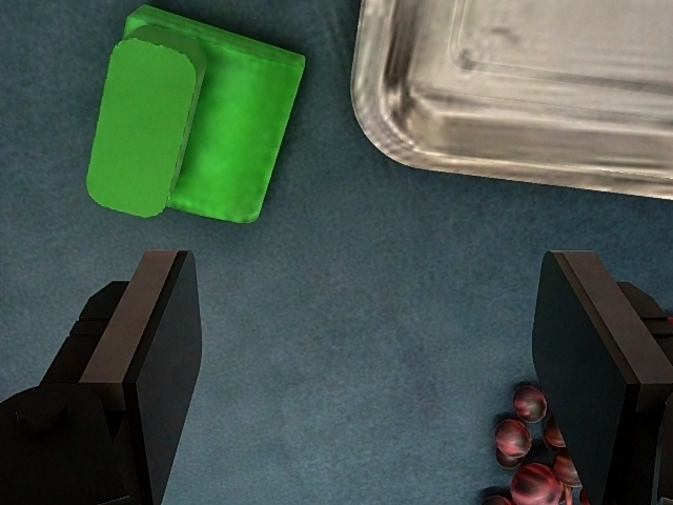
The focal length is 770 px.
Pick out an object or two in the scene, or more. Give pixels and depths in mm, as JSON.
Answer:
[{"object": "green toy block", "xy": [218, 140], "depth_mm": 283}]

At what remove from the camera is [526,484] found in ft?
1.164

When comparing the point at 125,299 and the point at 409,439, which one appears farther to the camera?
the point at 409,439

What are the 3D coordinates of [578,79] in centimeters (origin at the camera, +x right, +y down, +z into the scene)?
(9.4, -6.7, 30.0)

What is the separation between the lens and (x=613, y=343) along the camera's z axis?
9.6 centimetres

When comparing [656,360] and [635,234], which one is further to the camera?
[635,234]

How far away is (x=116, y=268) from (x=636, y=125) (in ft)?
0.736

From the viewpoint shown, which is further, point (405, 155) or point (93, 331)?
point (405, 155)

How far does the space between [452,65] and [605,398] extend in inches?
8.70

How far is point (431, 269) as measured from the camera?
13.31 inches

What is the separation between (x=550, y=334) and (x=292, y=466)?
289 millimetres

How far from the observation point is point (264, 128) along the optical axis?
0.933ft

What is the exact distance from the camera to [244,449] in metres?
0.381

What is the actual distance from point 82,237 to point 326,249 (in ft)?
0.340

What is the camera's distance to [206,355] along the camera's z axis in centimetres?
35.6

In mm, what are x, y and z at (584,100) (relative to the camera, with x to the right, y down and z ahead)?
(97, -60, 304)

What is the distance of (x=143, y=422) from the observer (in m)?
0.093

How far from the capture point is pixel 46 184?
318 mm
